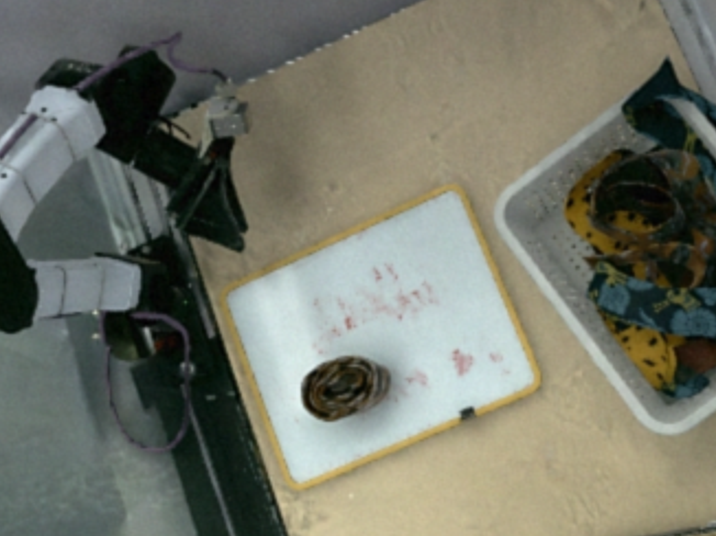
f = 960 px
From the lens, the dark rolled tie at x=370, y=374 is about 45.7 inches away.
Seen from the camera, the yellow tie at x=657, y=359 lies at a depth of 42.3 inches.
The whiteboard at x=337, y=291 is at a depth of 50.0 inches.
The depth of the spot at pixel x=537, y=95 is 48.9 inches.
The dark rolled tie at x=370, y=374 and the whiteboard at x=337, y=291 sit about 6.0 inches from each other.
